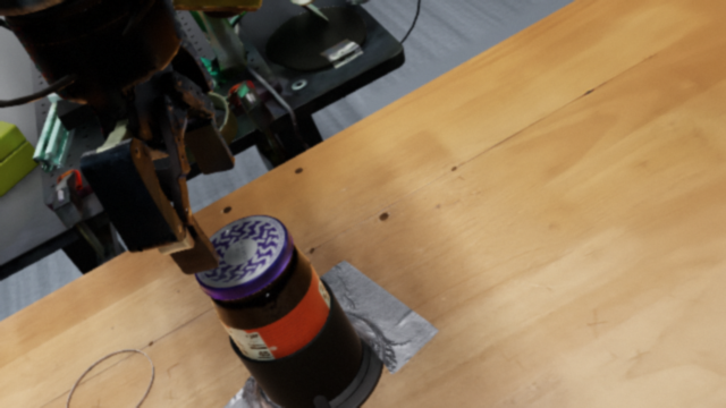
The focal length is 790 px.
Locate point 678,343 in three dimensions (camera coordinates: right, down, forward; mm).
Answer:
(204, 90, 512)

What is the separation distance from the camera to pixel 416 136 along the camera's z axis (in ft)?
2.52

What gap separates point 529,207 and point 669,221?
0.11m

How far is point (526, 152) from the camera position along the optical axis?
69.6cm

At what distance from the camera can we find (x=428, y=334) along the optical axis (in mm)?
585

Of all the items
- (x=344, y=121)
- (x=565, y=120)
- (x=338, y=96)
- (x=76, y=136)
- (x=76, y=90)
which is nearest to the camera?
(x=76, y=90)

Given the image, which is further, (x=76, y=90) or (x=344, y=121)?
(x=344, y=121)

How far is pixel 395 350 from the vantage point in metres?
0.58

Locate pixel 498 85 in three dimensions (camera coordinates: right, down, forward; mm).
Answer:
(134, -117, 783)

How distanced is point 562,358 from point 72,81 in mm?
353

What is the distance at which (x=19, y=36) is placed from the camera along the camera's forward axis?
14.72 inches

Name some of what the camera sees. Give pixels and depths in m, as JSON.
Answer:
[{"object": "black jar holder", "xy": [302, 381], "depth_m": 0.539}]

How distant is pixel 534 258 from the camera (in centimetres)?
60.4

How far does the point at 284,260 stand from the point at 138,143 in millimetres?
145

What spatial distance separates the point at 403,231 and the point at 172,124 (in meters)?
0.30

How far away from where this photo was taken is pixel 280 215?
0.75 metres

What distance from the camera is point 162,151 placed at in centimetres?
42.0

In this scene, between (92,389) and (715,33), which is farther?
(715,33)
